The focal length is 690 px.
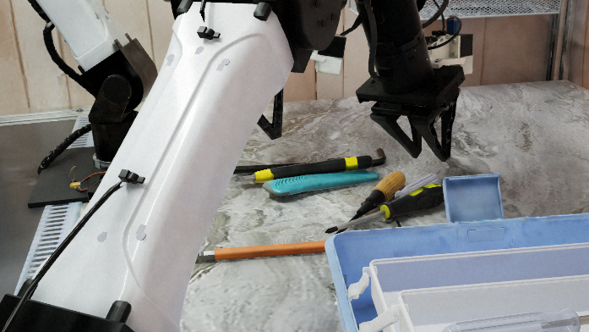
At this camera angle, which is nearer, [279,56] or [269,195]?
[279,56]

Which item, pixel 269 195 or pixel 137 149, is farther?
pixel 269 195

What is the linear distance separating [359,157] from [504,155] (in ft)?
0.677

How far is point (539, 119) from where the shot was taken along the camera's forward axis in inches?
40.03

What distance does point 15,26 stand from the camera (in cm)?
111.6

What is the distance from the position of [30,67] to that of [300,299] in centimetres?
75.4

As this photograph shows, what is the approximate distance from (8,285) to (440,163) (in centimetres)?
51.9

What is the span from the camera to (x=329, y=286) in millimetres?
612

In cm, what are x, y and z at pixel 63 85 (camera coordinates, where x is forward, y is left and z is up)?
(116.2, 38.7, 13.4)

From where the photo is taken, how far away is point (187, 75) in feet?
1.225

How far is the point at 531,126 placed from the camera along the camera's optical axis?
989 millimetres

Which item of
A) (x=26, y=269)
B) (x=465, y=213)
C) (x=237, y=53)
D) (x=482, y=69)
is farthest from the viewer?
(x=482, y=69)

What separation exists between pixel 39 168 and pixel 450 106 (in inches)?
20.67

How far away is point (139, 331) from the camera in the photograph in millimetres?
307

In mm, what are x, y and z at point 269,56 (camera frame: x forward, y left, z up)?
(396, 14, 63)

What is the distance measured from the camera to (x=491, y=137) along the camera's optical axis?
953mm

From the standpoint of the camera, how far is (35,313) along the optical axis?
0.306 metres
